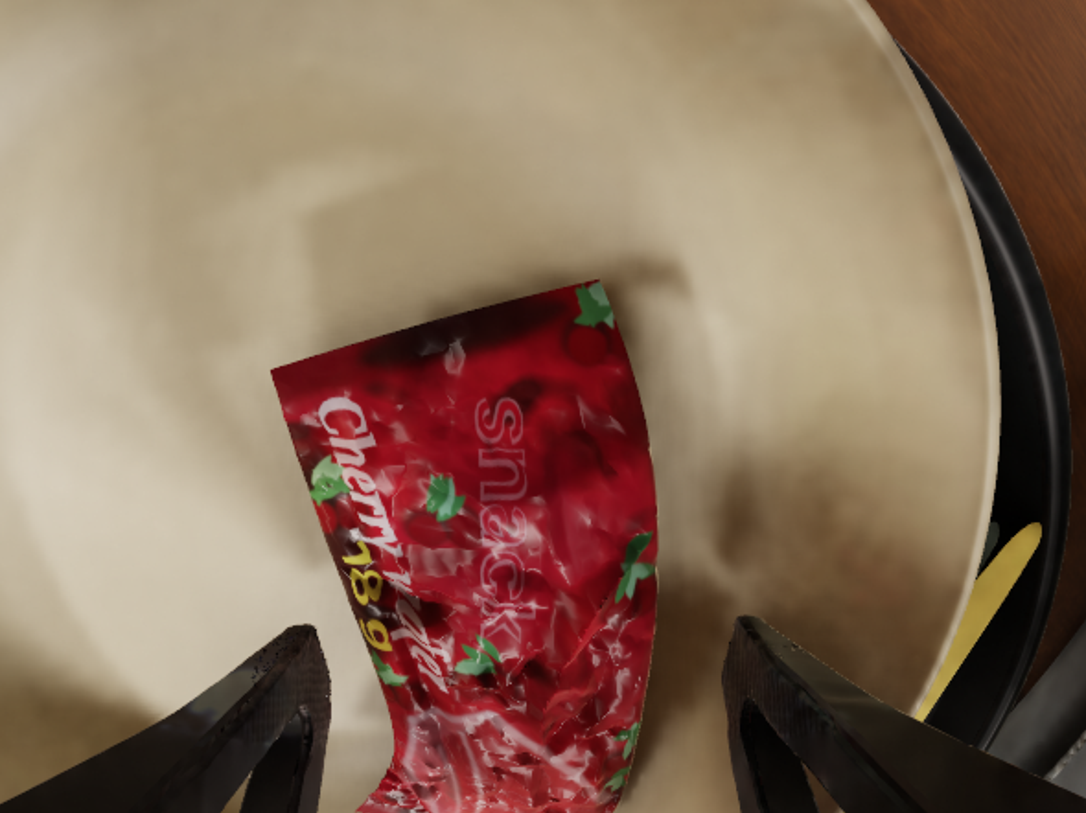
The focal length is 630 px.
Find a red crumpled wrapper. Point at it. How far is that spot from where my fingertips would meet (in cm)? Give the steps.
Where the fingertips would meet: at (524, 663), depth ≈ 9.4 cm
Red crumpled wrapper: at (551, 606), depth ≈ 8.6 cm
Forward = object depth − fingertip depth = 8.6 − 9.4 = -0.8 cm
Right of the fingertips ≈ 0.4 cm
Down from the fingertips ≈ -1.2 cm
Distance = √(forward² + right² + down²) = √((-0.8)² + 0.4² + (-1.2)²) = 1.5 cm
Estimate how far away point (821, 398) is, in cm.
8.3
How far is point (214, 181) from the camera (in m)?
0.080
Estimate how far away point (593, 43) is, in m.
0.067
